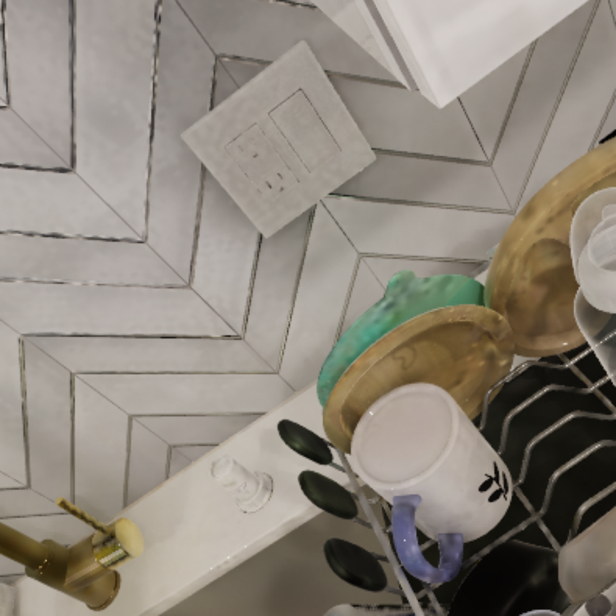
[INFO] the tap @ (x=77, y=566) z-depth: 690 millimeters.
[INFO] depth reading for point (x=300, y=24): 561 millimeters.
[INFO] depth of point (x=396, y=283): 472 millimeters.
